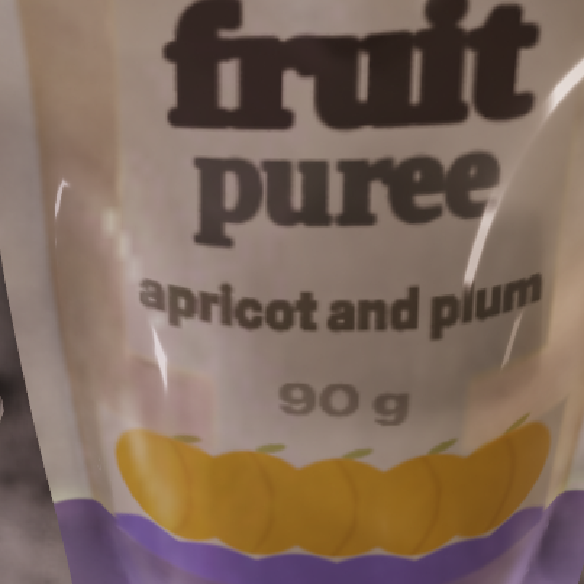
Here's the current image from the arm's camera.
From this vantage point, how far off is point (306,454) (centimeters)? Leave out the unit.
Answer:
11.8
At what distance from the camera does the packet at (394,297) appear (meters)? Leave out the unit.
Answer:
0.110
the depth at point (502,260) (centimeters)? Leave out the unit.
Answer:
11.1
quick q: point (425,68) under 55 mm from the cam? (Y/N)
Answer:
N
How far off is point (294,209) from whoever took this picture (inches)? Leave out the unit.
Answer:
4.2
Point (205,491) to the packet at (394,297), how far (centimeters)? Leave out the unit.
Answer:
3.4
